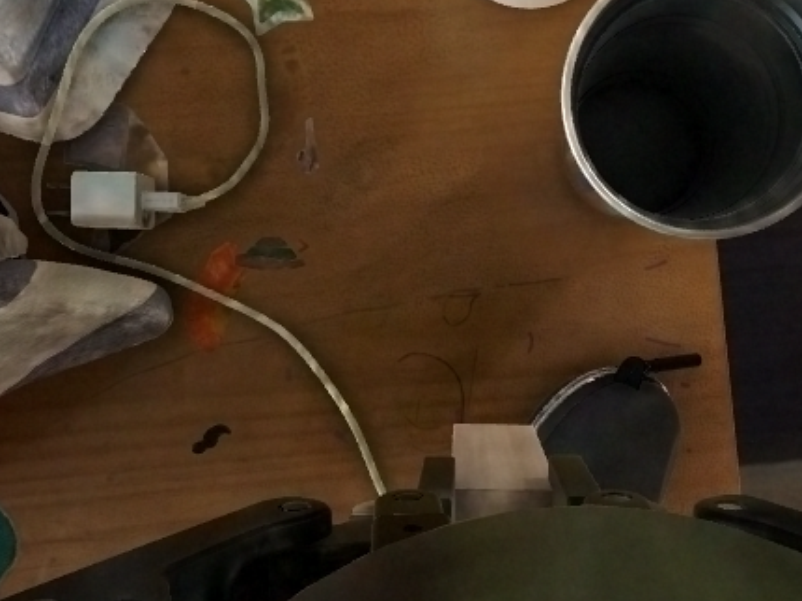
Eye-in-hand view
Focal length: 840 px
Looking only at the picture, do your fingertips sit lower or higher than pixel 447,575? Higher.
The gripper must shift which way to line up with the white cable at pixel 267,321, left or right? Left.
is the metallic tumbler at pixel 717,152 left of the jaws No.
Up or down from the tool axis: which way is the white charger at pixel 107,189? Up.
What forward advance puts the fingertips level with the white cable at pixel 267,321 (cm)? Roughly 21.0 cm.
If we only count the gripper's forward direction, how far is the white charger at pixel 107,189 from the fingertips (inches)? Roughly 7.4 in.
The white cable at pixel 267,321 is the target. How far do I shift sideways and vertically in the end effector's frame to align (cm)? 10.3 cm left, 2.6 cm up.
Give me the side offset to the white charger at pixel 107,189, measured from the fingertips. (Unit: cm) 16.9 cm left.
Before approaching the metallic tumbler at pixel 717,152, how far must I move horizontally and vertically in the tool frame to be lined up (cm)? 10.7 cm right, 10.5 cm up.
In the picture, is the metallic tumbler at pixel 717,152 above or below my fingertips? Above.
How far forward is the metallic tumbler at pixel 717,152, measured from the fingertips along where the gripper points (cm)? Roughly 19.7 cm.
